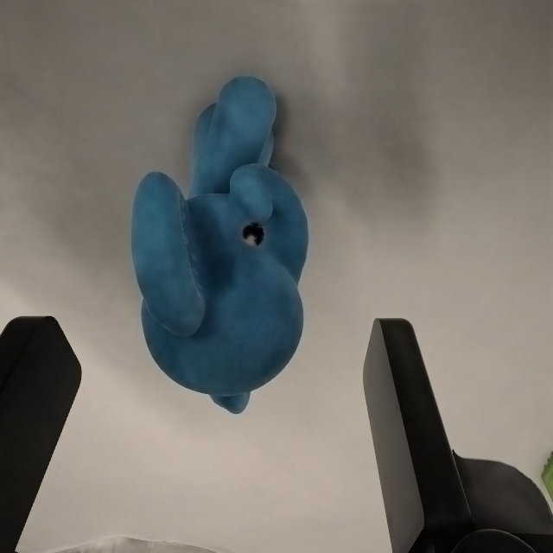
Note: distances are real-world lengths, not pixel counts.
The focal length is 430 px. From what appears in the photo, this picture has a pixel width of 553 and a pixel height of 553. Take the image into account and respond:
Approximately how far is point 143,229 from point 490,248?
0.16 metres

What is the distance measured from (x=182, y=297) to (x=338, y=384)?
194mm

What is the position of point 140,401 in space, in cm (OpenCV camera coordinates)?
(-8.3, 7.6, 26.0)

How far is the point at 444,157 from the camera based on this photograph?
0.15m

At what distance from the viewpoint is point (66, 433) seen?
0.29 metres

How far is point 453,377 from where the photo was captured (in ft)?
0.80

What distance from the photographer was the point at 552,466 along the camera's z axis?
308 mm

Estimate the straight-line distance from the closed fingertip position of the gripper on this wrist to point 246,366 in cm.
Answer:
1.2

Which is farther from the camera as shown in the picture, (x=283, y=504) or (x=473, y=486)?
(x=283, y=504)

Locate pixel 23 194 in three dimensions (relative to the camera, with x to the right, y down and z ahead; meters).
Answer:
(-0.095, -0.031, 0.161)

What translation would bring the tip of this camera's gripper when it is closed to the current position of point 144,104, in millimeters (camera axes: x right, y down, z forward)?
(-30, -65, 44)

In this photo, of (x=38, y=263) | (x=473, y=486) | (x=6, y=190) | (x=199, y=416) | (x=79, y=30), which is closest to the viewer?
(x=473, y=486)

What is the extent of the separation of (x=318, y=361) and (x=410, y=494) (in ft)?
0.56

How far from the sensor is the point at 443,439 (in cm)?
6.3

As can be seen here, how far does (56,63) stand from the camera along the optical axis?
0.425ft

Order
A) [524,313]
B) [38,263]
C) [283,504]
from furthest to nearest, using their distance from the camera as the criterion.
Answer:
[283,504]
[524,313]
[38,263]

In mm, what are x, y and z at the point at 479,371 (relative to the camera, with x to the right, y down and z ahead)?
(113, 53, 238)

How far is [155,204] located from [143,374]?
19.1 centimetres

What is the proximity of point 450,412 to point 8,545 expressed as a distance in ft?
0.84

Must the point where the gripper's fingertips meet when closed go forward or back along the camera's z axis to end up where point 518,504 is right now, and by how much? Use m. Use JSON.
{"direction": "back", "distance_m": 0.035}

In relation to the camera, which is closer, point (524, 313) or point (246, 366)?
point (246, 366)

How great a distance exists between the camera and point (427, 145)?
0.484ft

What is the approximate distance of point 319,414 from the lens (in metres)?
0.27

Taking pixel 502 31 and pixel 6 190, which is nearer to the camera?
pixel 502 31

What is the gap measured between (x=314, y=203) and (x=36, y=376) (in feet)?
0.37

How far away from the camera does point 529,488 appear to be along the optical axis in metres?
0.06

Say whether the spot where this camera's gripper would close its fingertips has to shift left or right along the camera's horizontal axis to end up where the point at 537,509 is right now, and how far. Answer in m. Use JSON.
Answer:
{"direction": "right", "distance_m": 0.049}
